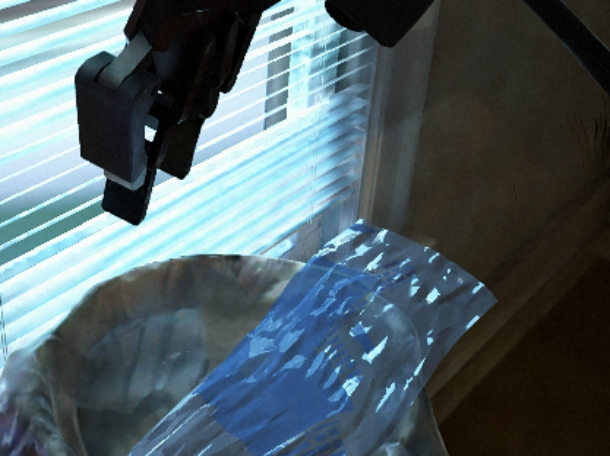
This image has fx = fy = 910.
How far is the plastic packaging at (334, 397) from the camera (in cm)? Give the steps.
Real span ≈ 9.7 cm
Edges: (258, 326), (383, 442)
Span in the image = sqrt((383 - 258)^2 + (442 - 326)^2) = 171 px
Distance from the camera = focal length * real span / span in the image = 910 * 9.7 / 171 = 51.6 cm
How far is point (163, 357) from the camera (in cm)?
58.6
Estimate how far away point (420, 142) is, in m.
1.172
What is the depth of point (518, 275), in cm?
176.9
